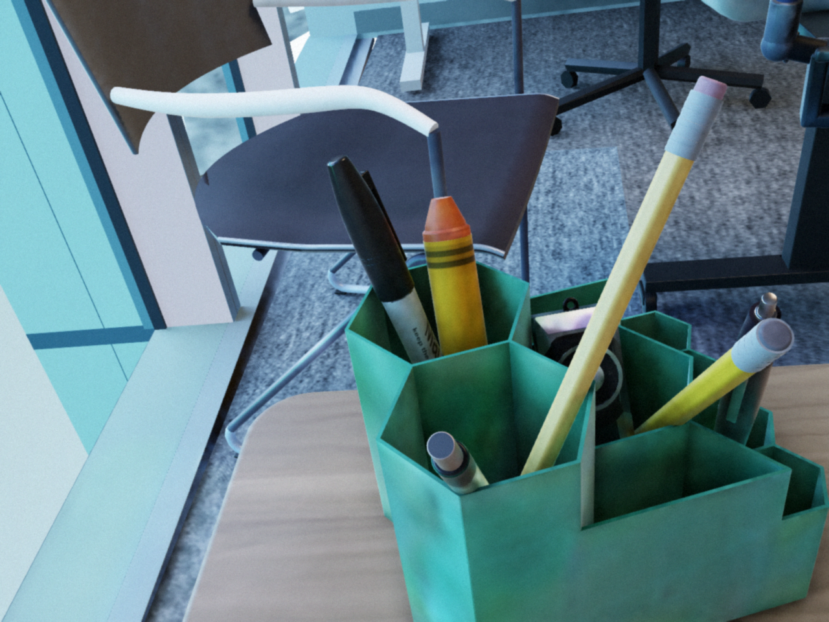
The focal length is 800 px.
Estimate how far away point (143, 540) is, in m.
1.254
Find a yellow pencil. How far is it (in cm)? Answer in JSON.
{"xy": [679, 164], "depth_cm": 18.6}
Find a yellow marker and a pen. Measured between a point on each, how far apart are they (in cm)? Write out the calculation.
Yellow marker: at (442, 256), depth ≈ 25.6 cm
Pen: at (427, 347), depth ≈ 26.9 cm
Difference across the image ≈ 3.0 cm
Depth difference = 26.9 − 25.6 = 1.3 cm
Total distance = √(difference across the image² + depth difference²) = √(3.0² + 1.3²) = 3.3 cm
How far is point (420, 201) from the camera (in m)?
1.152
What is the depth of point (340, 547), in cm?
28.8
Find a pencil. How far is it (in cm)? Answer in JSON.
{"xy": [697, 396], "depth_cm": 20.4}
